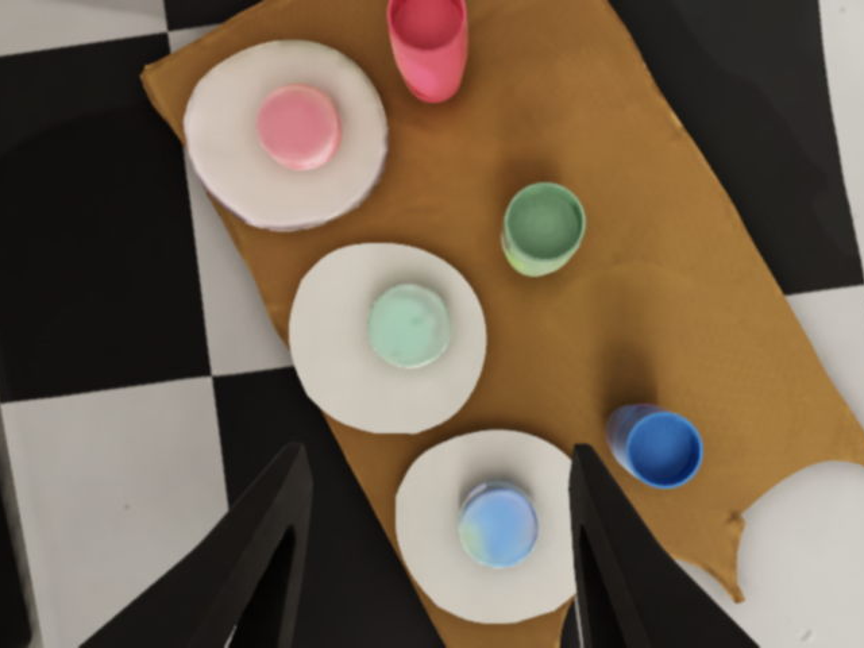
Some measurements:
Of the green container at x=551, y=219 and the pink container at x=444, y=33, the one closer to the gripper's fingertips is the green container.
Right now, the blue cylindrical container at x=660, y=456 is 10 cm from the gripper tips.
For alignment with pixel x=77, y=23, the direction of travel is left.
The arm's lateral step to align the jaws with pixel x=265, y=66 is 7 cm to the left.
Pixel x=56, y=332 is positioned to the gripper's left.
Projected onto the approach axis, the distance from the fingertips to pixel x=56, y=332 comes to 11 cm.
